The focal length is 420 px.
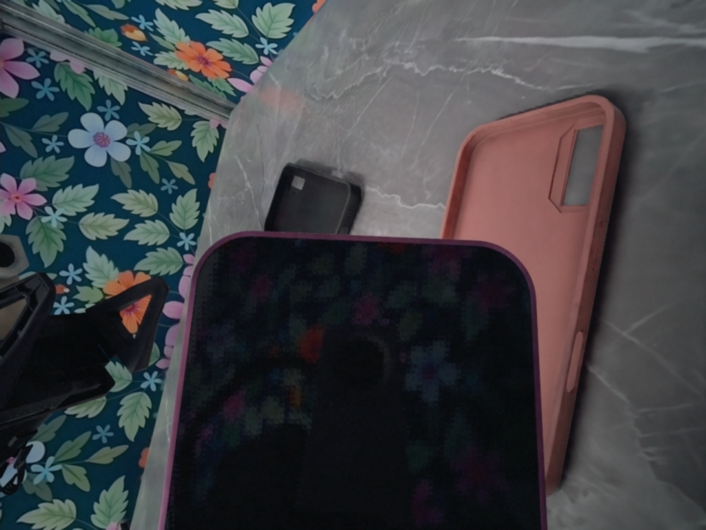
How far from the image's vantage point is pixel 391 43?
31.8cm

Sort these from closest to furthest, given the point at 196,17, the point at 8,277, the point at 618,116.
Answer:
the point at 618,116 < the point at 8,277 < the point at 196,17

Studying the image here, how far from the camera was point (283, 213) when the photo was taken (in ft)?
1.348

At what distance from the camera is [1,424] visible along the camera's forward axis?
0.255 metres

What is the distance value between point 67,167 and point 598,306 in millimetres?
780

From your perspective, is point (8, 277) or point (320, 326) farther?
point (8, 277)

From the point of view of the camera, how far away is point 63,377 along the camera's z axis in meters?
0.290

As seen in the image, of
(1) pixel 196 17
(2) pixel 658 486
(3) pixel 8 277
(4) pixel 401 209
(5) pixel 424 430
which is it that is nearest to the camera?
(5) pixel 424 430

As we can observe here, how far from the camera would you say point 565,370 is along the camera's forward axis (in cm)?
14.0

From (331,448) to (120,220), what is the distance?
753mm

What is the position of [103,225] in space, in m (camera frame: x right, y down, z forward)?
(-0.417, -0.066, 0.700)

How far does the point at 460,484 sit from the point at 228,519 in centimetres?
4.4

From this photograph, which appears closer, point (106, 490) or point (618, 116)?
point (618, 116)

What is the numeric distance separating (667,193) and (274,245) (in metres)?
0.131

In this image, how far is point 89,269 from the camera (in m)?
0.686

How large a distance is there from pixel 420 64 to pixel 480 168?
0.113m

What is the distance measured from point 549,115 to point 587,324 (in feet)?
0.291

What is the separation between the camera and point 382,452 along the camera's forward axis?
0.081 m

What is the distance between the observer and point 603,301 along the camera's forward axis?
0.481 feet

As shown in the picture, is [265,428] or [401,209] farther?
[401,209]

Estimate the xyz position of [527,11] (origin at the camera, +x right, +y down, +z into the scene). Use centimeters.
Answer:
(8.7, -12.7, 20.9)

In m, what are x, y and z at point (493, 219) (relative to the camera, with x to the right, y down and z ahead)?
(0.065, -0.021, 0.192)

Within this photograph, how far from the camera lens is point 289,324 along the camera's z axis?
86mm
